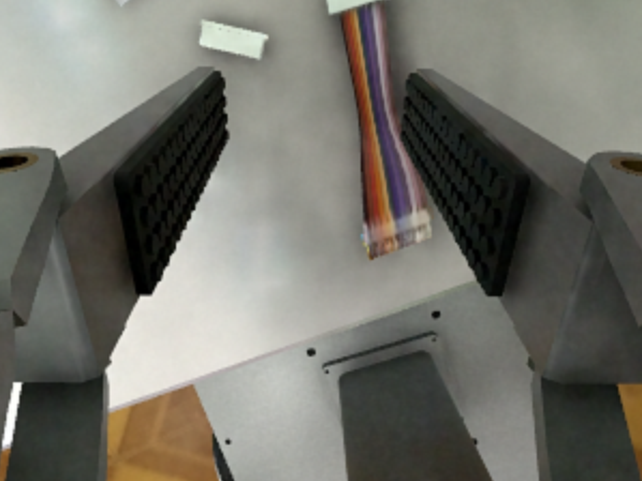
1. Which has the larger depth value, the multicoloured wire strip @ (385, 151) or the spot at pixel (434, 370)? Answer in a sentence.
Of the multicoloured wire strip @ (385, 151) and the spot at pixel (434, 370), the camera is farther from the spot at pixel (434, 370).
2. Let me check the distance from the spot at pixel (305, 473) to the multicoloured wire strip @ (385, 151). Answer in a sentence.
The multicoloured wire strip @ (385, 151) lies at a distance from the spot at pixel (305, 473) of about 27.5 inches.
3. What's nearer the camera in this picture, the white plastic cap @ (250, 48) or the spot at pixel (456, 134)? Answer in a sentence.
Looking at the white plastic cap @ (250, 48) and the spot at pixel (456, 134), the camera sits closer to the spot at pixel (456, 134).
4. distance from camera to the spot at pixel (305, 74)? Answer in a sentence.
Seen from the camera, the spot at pixel (305, 74) lies at a depth of 6.1 inches.
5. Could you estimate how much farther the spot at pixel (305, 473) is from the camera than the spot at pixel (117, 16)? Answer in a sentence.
In this image, the spot at pixel (305, 473) is behind the spot at pixel (117, 16) by roughly 23.2 inches.
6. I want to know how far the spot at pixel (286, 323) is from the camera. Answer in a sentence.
The spot at pixel (286, 323) appears at a camera distance of 7.2 inches.
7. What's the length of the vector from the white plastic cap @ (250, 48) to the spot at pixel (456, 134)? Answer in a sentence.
The segment joining the white plastic cap @ (250, 48) and the spot at pixel (456, 134) has a length of 3.7 inches.
